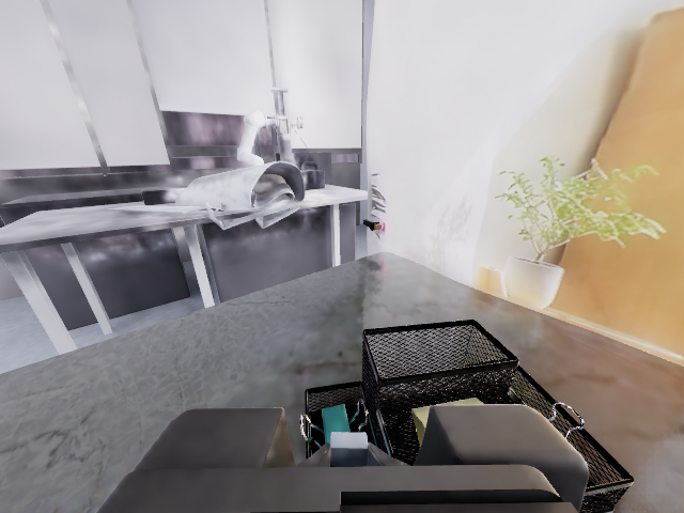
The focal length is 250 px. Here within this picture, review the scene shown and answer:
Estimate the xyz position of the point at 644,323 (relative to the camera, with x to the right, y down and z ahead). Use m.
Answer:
(0.374, 0.082, 0.306)

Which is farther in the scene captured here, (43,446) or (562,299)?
(562,299)

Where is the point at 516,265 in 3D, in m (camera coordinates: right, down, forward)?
(0.283, 0.015, 0.402)

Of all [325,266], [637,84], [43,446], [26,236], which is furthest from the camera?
[325,266]

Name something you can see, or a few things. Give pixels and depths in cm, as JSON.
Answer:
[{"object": "black mesh desk organizer", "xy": [384, 432], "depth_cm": 15.9}, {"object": "teal binder clip", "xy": [335, 421], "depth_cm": 20.6}]

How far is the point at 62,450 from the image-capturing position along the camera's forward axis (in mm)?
216

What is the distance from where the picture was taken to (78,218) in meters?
1.09

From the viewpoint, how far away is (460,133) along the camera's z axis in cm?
40.6

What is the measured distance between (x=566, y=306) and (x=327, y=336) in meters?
0.35

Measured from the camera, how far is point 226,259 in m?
1.36

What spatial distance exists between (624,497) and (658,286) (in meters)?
0.24

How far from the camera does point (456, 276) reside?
479mm

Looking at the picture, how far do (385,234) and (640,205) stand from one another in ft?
1.40

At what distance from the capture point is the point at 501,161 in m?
0.38

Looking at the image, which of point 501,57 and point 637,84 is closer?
point 637,84

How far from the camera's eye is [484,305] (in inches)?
16.02

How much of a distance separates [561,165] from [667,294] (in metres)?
0.19

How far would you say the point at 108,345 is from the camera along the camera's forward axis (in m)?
0.34
